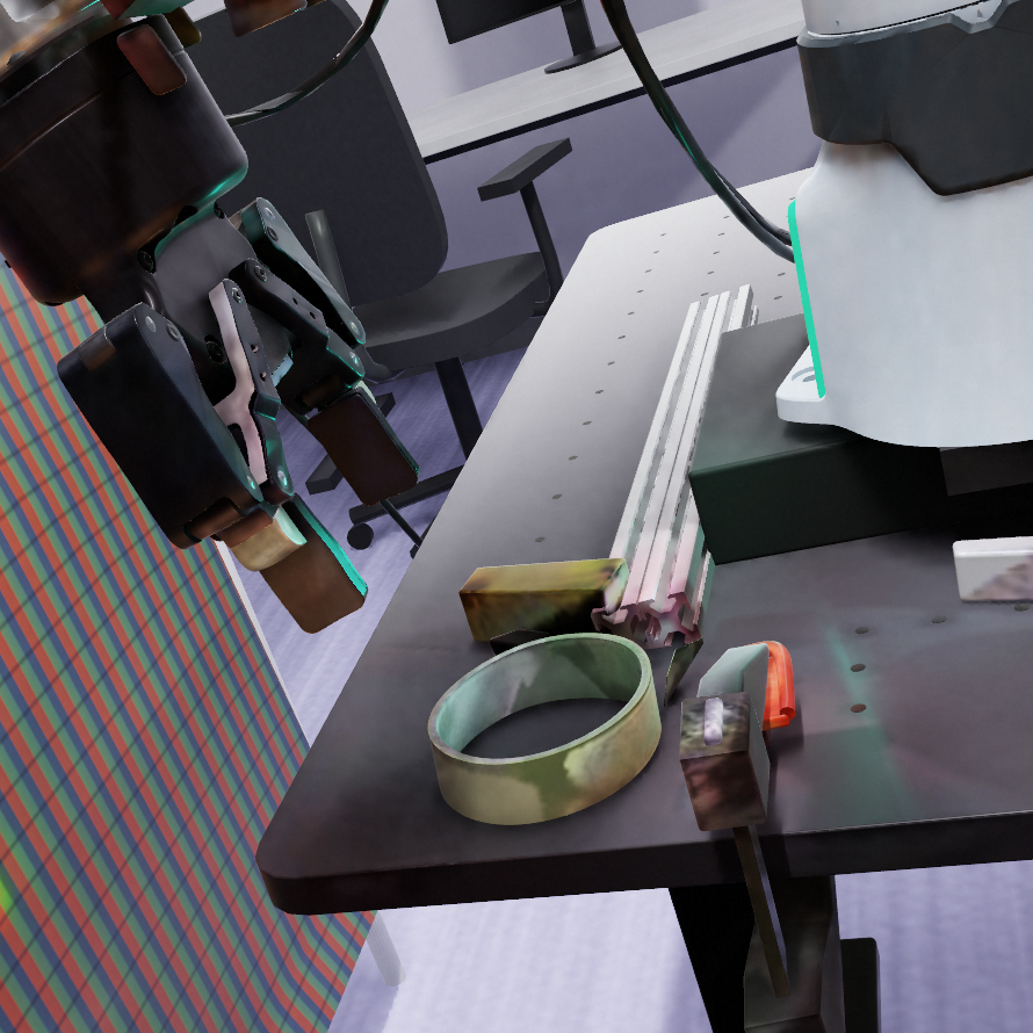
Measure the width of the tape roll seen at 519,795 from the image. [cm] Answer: The real-world width of the tape roll seen at 519,795 is close to 7.9 cm.
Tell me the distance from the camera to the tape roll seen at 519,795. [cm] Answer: The scene depth at the tape roll seen at 519,795 is 48.1 cm.
